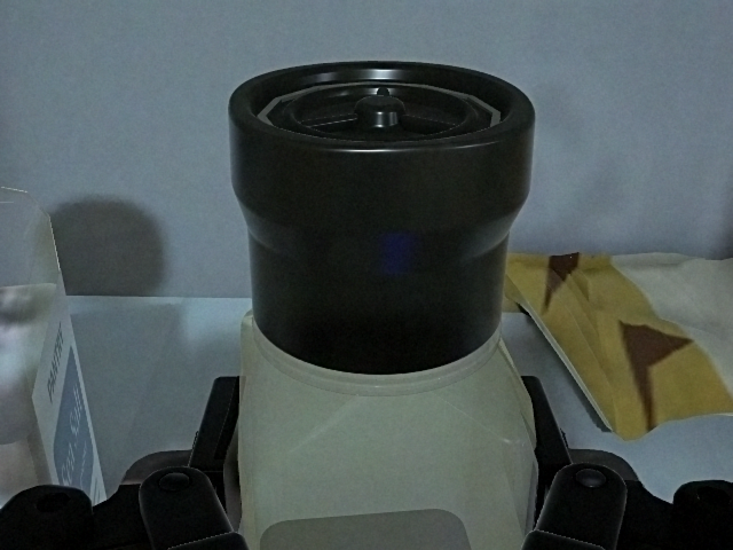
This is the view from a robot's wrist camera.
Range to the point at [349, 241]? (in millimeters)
130 millimeters.
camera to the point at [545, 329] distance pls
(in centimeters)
37 centimeters.
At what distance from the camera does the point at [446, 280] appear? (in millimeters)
138 millimeters.
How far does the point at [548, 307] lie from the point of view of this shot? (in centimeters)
38 centimeters.
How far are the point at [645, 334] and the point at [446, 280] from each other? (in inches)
9 inches.
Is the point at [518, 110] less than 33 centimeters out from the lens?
Yep.
